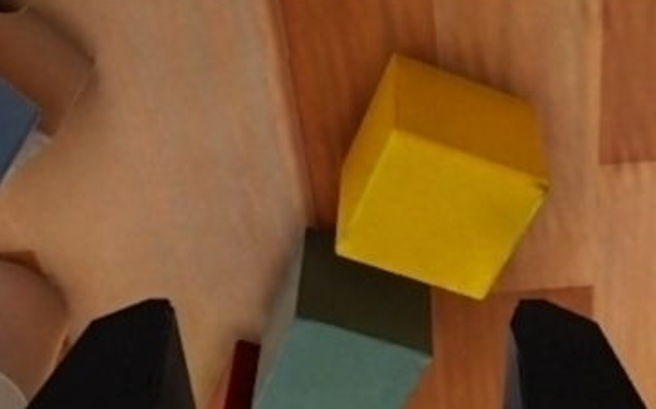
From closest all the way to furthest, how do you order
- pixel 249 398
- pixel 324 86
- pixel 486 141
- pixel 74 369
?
pixel 74 369
pixel 486 141
pixel 324 86
pixel 249 398

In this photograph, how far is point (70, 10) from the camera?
18.5cm

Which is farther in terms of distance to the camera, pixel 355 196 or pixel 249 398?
pixel 249 398

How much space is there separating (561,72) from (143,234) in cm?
9.4

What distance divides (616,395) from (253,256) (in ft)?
0.37

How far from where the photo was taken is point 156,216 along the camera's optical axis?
211 mm

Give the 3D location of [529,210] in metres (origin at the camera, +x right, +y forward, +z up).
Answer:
(0.035, 0.169, -0.001)

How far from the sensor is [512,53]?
0.18 m

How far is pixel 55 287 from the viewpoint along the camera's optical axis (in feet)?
0.74

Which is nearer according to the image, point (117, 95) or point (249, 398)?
point (117, 95)

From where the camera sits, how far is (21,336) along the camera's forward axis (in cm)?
20.7

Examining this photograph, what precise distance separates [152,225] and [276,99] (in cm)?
4.2

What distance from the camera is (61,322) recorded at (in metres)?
0.22

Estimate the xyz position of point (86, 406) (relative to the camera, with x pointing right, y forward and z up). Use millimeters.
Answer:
(-28, 119, -24)

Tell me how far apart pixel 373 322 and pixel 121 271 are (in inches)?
2.42

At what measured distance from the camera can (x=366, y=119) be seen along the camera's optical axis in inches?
7.45

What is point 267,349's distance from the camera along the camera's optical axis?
0.21 metres

